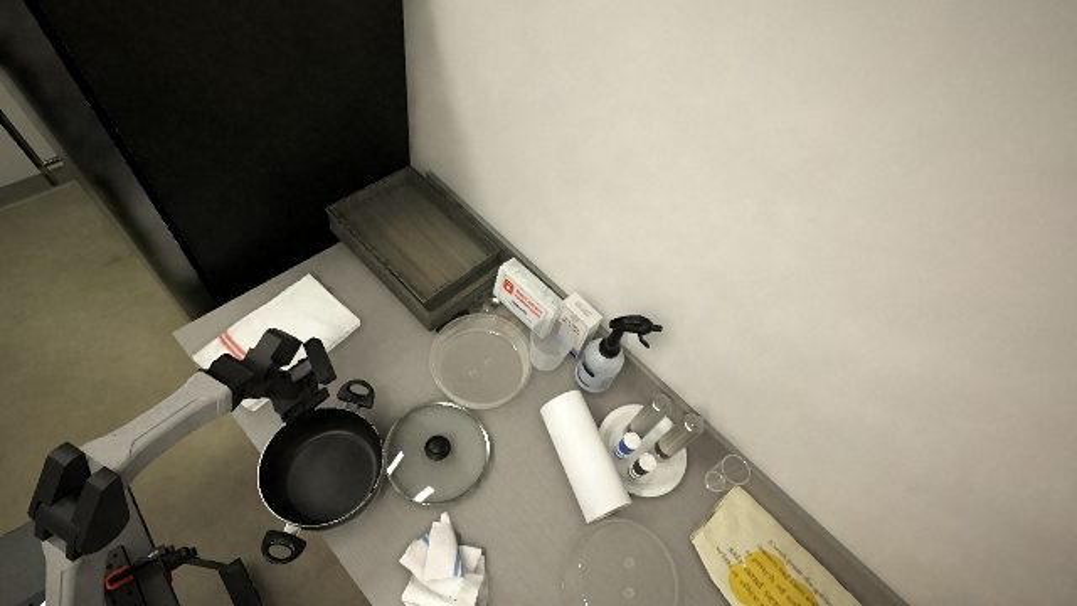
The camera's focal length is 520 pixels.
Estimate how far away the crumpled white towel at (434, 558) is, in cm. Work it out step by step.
Physical size ≈ 17.5 cm
Edge pixels: (400, 558), (484, 558)
Size in the image = 484 − 400 = 84 px
Depth = focal length × physical size ÷ size in the image = 520 × 17.5 ÷ 84 = 108.3 cm
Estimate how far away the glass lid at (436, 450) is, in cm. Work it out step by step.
Physical size ≈ 24.5 cm
Edge pixels: (436, 400), (436, 506)
Size in the image = 506 − 400 = 106 px
Depth = focal length × physical size ÷ size in the image = 520 × 24.5 ÷ 106 = 120.2 cm
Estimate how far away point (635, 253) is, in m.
1.121
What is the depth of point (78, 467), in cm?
66.7
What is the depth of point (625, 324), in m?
1.148
